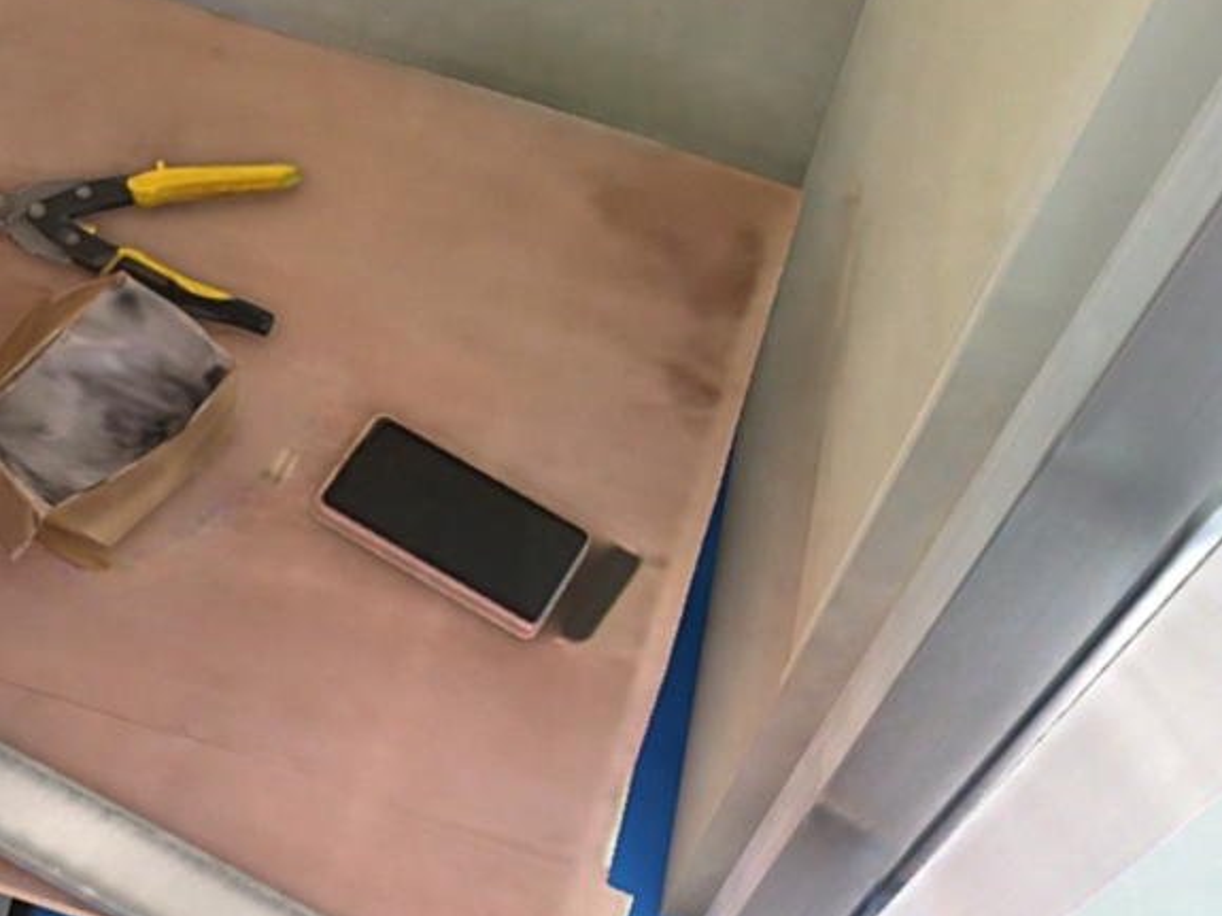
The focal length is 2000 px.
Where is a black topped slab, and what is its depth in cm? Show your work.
Position in the image: (502, 547)
Opposite edges: (340, 459), (563, 589)
Span in the image = sqrt((563 - 340)^2 + (589 - 459)^2) = 258 px
Actual span: about 15.9 cm
Depth = focal length * actual span / span in the image = 2000 * 15.9 / 258 = 123.3 cm
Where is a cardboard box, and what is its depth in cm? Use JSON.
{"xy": [81, 515], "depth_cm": 114.3}
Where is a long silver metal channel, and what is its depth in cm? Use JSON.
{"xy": [107, 842], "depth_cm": 111.6}
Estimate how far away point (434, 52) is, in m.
1.86
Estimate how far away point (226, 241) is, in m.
1.32
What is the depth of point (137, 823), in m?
1.10
